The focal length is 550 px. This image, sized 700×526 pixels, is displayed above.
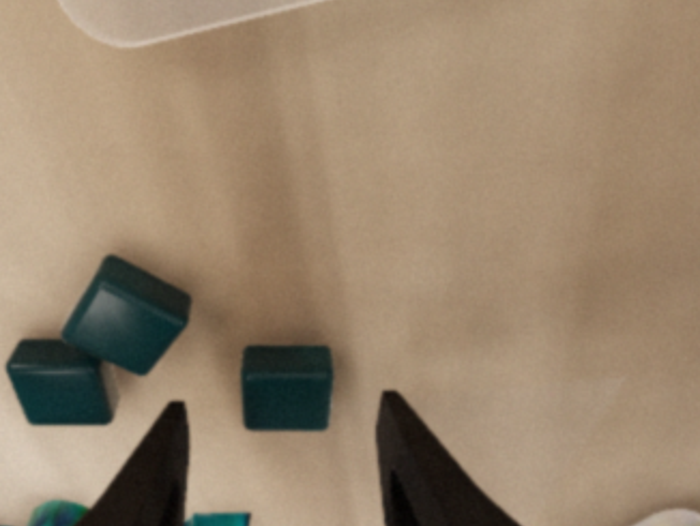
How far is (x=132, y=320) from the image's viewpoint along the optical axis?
0.101m

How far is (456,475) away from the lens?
0.282ft

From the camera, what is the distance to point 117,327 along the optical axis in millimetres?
102

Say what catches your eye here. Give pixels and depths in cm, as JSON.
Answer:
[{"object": "dark teal candy", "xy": [288, 385], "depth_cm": 11.6}]

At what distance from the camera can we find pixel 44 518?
0.142 m
